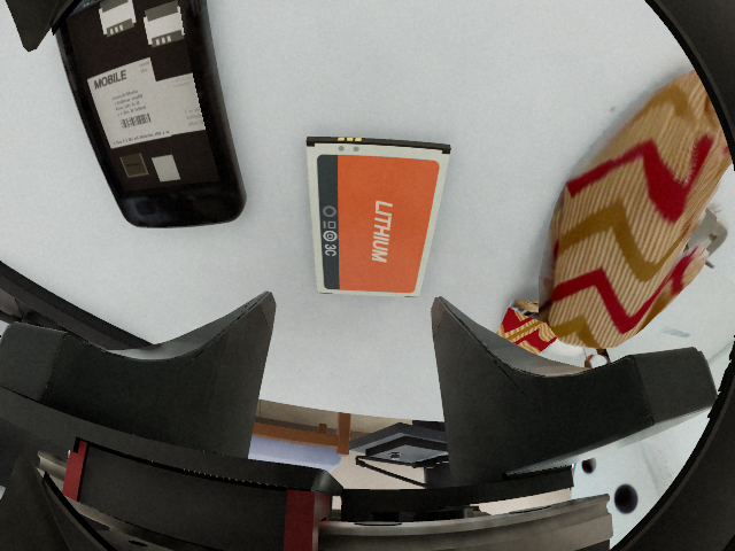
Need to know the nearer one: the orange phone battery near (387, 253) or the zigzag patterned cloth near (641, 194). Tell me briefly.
It looks like the zigzag patterned cloth is nearer.
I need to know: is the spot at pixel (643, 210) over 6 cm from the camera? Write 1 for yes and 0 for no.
1
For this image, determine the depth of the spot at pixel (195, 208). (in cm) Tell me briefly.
13.7 cm or so.
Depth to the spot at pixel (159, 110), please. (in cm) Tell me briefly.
I'd estimate 10.8 cm.
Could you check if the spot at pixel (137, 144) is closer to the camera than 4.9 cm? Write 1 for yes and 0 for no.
0
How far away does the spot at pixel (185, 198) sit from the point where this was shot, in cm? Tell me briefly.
I'd say 13.3 cm.
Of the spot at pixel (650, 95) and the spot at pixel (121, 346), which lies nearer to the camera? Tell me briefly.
The spot at pixel (650, 95) is in front.
